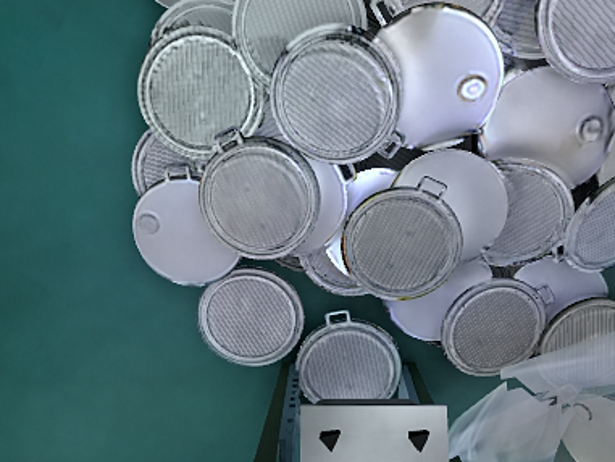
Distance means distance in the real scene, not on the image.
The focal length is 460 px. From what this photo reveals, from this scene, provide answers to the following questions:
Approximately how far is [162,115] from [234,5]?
42mm

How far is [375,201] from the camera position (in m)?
0.153

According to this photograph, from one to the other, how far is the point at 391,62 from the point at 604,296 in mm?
122

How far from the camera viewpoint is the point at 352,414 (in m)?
0.083

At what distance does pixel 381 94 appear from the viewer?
5.46 inches

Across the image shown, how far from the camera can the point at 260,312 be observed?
0.179 metres

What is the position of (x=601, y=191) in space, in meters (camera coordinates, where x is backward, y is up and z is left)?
(-0.143, 0.013, -0.094)

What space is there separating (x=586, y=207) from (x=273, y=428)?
0.405 ft

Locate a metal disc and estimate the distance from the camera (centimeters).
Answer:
(346,357), 17.7 centimeters

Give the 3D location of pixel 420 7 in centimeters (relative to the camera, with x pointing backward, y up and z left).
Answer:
(-12.9, 6.3, -3.2)

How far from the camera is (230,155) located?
0.154 metres

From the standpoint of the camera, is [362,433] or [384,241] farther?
[384,241]

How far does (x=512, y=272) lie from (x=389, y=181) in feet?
0.202

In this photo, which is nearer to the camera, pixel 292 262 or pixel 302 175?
pixel 302 175

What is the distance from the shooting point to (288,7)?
0.140m

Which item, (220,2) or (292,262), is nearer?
(220,2)

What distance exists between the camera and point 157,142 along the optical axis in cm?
16.4

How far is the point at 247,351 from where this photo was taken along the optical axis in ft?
0.600
